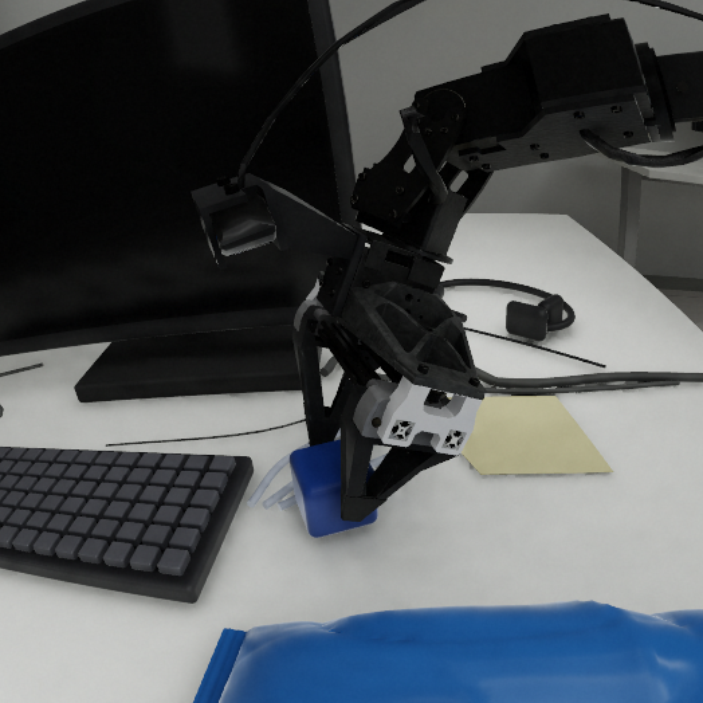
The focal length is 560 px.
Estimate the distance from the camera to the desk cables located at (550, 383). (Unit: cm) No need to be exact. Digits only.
47
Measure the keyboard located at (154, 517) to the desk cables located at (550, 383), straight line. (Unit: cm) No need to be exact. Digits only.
34
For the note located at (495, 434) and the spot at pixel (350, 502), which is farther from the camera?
note located at (495, 434)
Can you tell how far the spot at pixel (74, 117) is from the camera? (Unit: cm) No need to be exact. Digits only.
40
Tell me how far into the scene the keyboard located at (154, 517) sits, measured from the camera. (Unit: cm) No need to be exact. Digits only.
32
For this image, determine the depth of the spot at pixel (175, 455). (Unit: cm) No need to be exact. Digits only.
38
